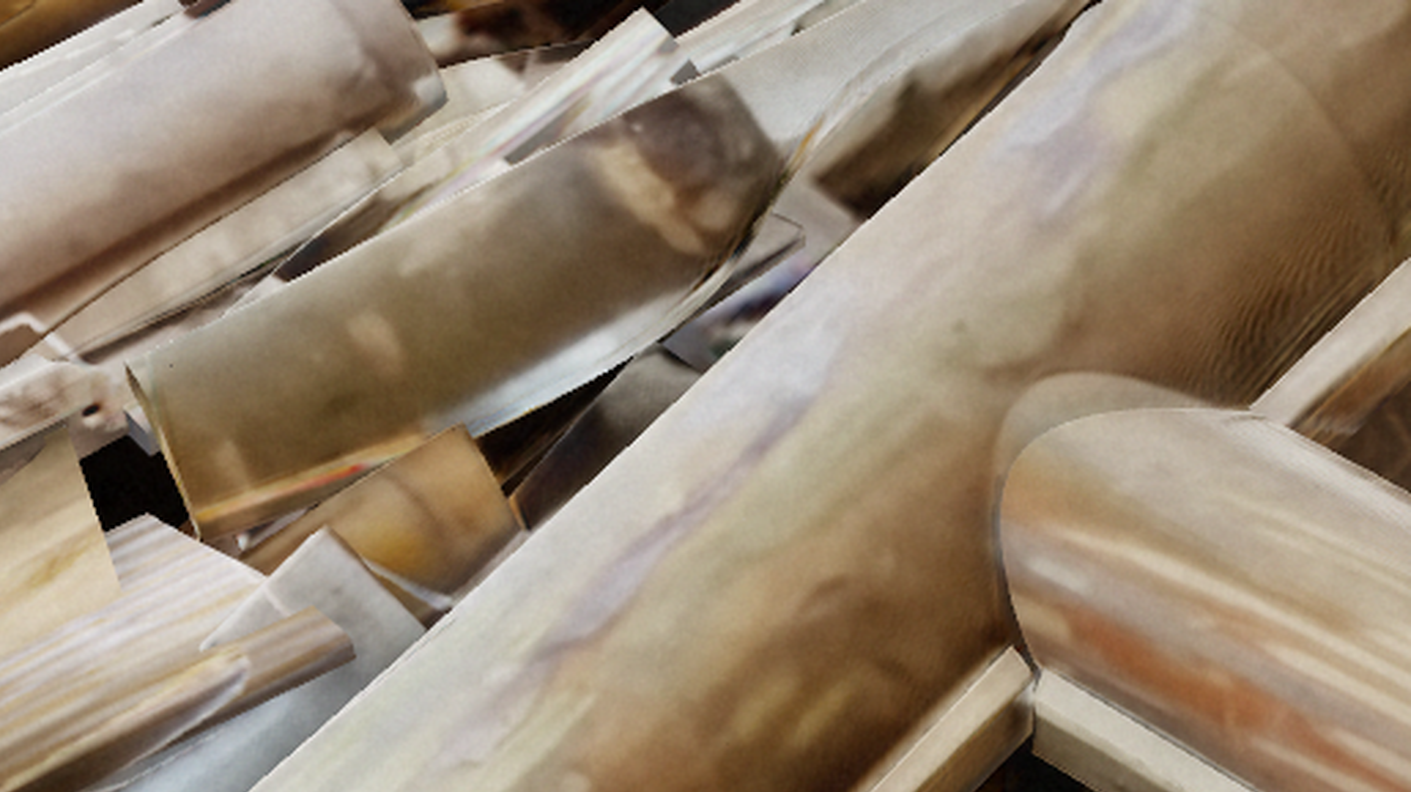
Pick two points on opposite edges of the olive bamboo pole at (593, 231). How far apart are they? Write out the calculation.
Physical span ≈ 5.0 cm
Edge pixels: (550, 147), (651, 345)
Span in the image = √((651 − 550)² + (345 − 147)²) = 222 px
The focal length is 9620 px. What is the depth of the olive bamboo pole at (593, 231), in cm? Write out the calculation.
Distance = focal length × physical span ÷ span in the image = 9620 × 5.0 ÷ 222 = 216.7 cm
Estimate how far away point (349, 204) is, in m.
2.18
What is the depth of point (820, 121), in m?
2.18
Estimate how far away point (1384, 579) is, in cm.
207.9
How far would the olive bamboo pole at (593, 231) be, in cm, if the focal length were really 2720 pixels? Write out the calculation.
Distance = focal length × physical span ÷ span in the image = 2720 × 5.0 ÷ 222 = 61.3 cm
